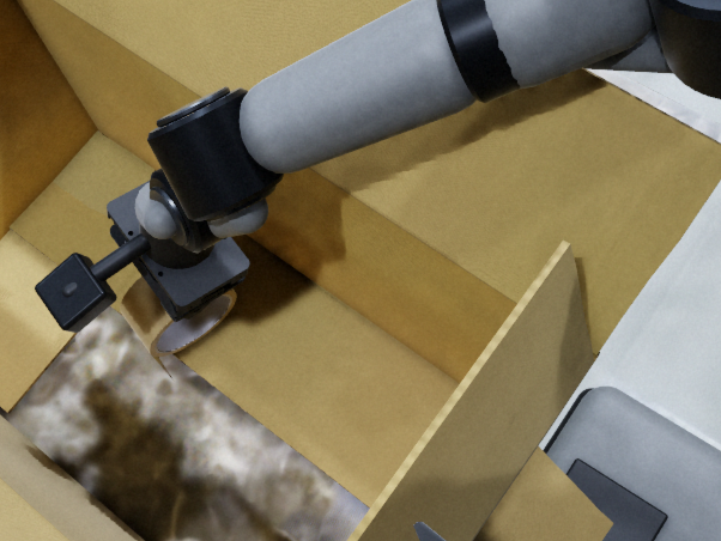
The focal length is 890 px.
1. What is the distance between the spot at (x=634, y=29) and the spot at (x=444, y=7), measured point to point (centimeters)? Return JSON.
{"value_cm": 8.8}
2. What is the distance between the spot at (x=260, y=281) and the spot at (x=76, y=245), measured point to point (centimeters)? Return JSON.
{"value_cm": 19.1}
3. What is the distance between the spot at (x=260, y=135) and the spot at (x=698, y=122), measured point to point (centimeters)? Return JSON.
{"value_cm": 57.1}
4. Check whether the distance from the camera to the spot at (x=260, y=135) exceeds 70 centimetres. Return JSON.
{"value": false}
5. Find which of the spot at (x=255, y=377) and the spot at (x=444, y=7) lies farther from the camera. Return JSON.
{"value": "spot at (x=255, y=377)"}
